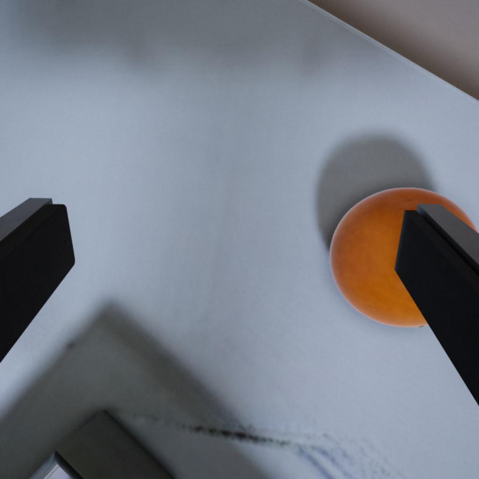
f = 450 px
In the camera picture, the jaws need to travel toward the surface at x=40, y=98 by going up.
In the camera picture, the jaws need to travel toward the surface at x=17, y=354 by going down.
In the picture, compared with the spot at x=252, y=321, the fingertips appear higher.
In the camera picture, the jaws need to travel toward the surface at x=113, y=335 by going down.
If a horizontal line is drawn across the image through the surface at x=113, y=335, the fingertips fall above it.
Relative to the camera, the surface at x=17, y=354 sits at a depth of 16.4cm.
